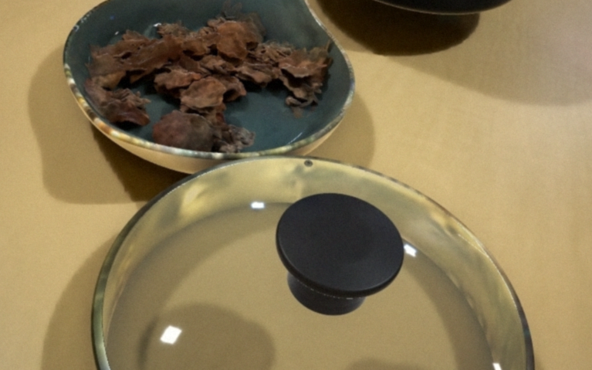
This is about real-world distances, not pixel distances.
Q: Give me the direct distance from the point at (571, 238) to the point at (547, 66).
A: 18.9 cm.
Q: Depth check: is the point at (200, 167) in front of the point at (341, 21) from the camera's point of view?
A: Yes.
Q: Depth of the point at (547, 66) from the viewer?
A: 57.1 cm.
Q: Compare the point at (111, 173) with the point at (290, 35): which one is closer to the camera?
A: The point at (111, 173).
